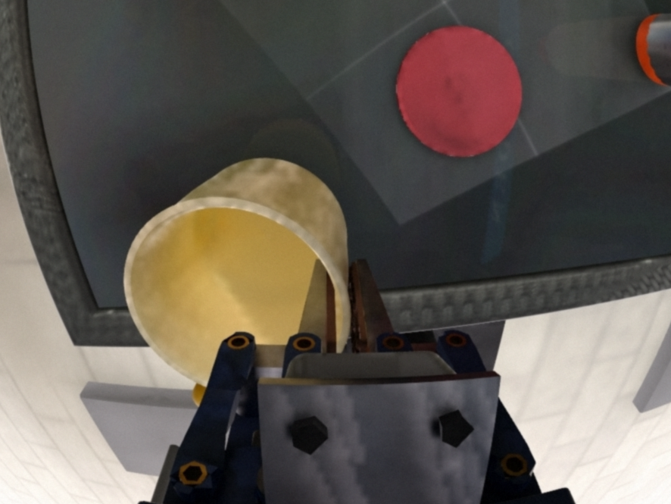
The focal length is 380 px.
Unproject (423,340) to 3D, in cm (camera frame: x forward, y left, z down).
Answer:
(63.8, -15.2, 15.2)

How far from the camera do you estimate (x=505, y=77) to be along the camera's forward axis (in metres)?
0.222

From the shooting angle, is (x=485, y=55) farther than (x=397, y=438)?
Yes

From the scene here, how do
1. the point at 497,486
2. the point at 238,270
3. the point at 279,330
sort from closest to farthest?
the point at 497,486 → the point at 279,330 → the point at 238,270

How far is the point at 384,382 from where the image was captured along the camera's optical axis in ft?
0.129

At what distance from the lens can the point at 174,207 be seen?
123 mm

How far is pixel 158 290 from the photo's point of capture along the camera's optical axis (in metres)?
0.162

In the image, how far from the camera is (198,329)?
7.04 inches

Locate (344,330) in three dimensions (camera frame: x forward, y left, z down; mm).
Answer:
(141, -4, 29)

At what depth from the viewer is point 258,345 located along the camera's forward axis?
0.356 ft

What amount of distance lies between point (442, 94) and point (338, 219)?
0.395ft

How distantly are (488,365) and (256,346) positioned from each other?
0.821m

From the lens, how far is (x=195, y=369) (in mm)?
161

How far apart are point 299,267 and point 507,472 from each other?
165 mm

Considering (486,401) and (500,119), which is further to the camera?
(500,119)

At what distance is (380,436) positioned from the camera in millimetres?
39

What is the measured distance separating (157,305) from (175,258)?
0.096 ft
